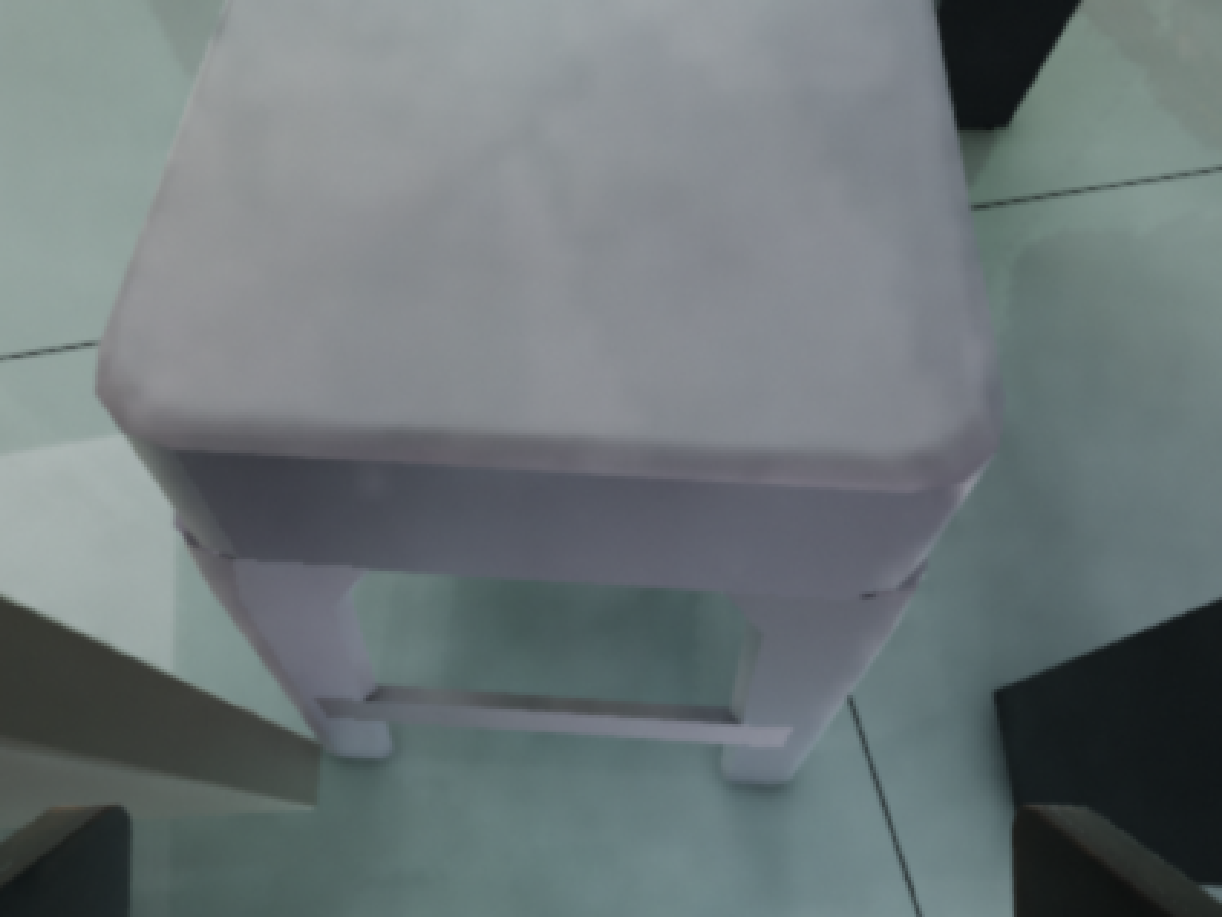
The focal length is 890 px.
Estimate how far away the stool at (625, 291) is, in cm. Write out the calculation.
Actual size: about 24.5 cm
Edges: (126, 269), (987, 307)
Apparent size = sqrt((987 - 126)^2 + (307 - 269)^2) = 862 px
Distance from the camera = focal length * actual size / apparent size = 890 * 24.5 / 862 = 25.3 cm
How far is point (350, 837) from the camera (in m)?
0.558
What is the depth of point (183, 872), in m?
0.548
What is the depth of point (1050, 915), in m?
0.079
